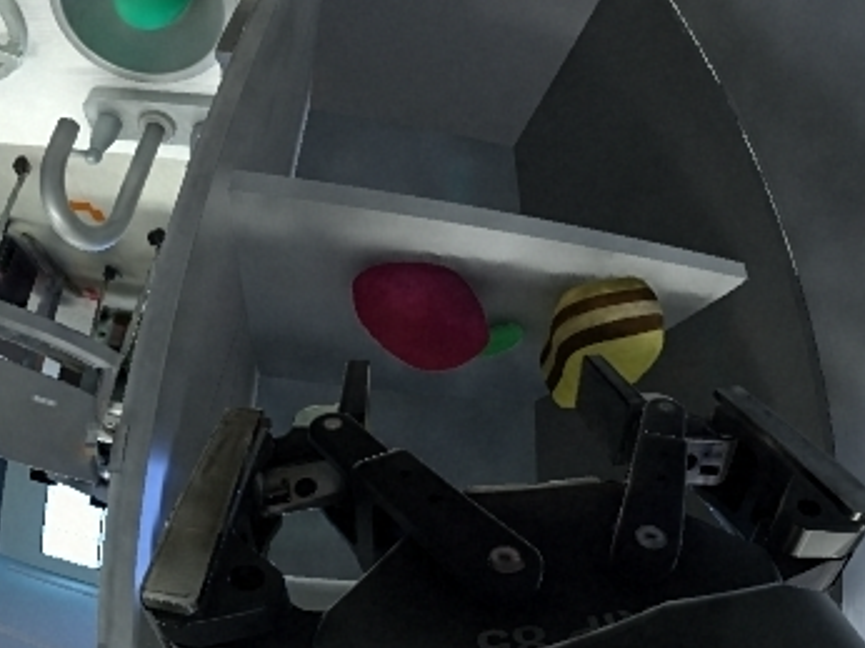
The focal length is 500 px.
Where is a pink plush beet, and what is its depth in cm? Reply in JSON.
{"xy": [403, 301], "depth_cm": 17.7}
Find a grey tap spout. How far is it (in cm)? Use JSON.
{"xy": [51, 163], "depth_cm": 27.9}
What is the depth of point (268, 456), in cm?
10.4
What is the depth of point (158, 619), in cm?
5.4
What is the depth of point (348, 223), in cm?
18.2
